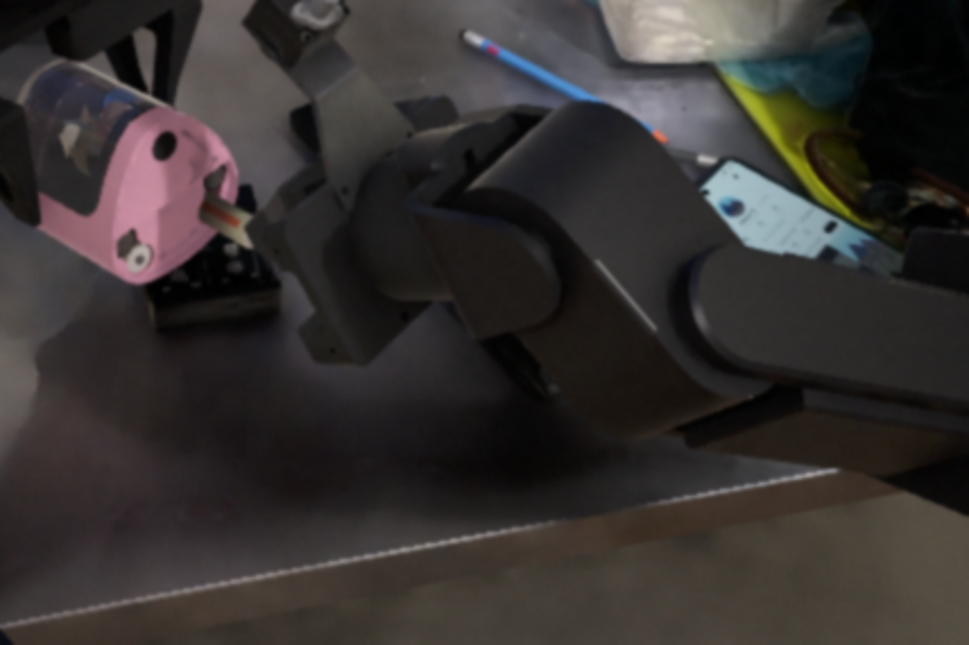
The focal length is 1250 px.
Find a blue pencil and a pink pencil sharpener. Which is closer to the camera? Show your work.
Blue pencil: at (494, 50), depth ≈ 81.3 cm
Pink pencil sharpener: at (173, 150), depth ≈ 53.3 cm
Depths: 53.3 < 81.3
Closer to the camera: pink pencil sharpener
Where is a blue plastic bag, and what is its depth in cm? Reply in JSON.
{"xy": [843, 50], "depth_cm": 83.6}
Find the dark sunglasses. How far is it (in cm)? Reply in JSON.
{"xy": [927, 213], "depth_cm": 73.4}
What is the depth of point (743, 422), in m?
0.435
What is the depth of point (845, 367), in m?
0.411
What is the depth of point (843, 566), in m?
1.431
